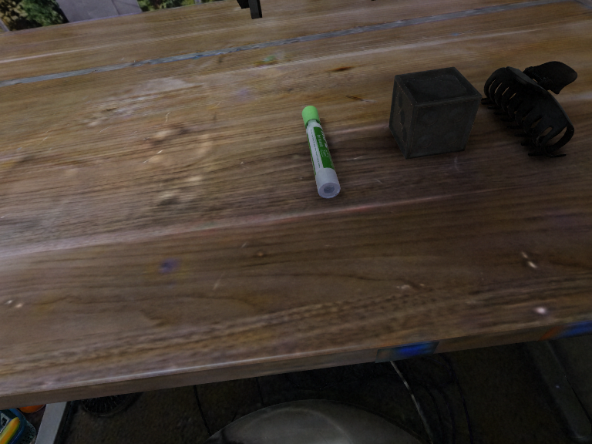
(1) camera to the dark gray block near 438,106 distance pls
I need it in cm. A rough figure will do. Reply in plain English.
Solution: Maybe 27 cm.
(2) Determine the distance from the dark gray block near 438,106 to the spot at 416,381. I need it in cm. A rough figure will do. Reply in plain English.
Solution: 91 cm or so.
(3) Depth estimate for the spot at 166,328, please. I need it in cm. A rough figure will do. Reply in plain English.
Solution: 22 cm, roughly.
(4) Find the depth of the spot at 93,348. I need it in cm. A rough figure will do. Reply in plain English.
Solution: Estimated at 21 cm.
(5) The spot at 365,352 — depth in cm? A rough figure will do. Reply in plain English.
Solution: Close to 20 cm.
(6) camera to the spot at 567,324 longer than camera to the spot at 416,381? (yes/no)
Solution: No
